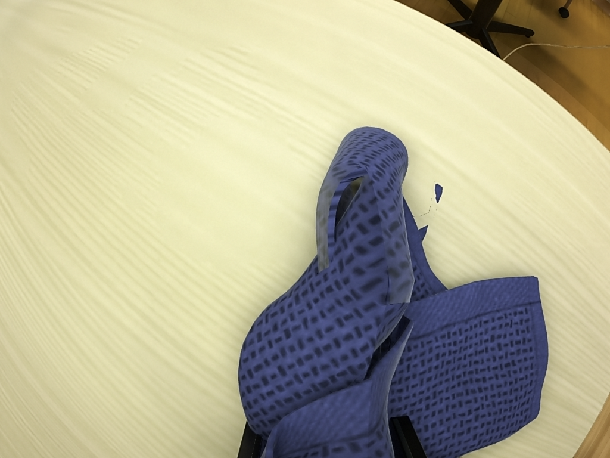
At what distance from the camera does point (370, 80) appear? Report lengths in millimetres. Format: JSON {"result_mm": 159}
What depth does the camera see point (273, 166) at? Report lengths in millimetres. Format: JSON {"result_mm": 153}
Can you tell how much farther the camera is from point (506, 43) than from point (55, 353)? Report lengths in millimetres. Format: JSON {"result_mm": 820}
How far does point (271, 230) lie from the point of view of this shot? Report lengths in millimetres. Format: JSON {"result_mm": 147}
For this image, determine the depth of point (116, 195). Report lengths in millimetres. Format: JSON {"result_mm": 155}
